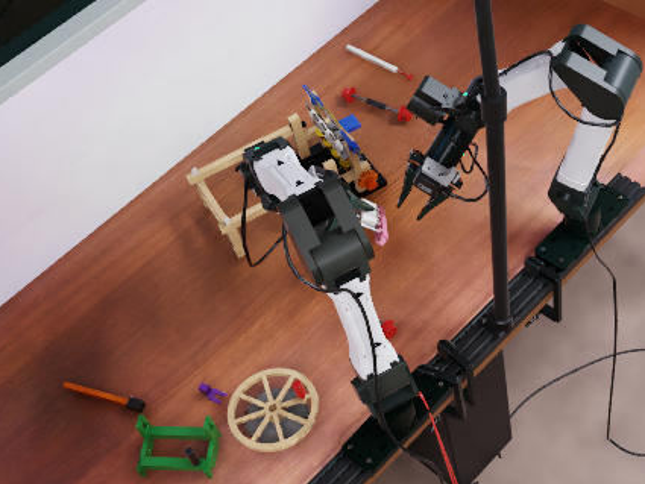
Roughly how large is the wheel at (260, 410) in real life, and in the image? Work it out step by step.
Actual span ~ 15.3 cm
Opposite edges: (227, 410), (318, 410)
Span in the image = 318 - 227 = 91 px
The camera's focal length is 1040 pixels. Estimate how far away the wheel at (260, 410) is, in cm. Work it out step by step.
Depth = focal length * actual span / span in the image = 1040 * 15.3 / 91 = 174.9 cm
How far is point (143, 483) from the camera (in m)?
1.701
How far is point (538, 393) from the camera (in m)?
2.541
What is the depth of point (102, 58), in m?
1.830
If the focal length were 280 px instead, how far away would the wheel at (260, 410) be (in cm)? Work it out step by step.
Depth = focal length * actual span / span in the image = 280 * 15.3 / 91 = 47.1 cm
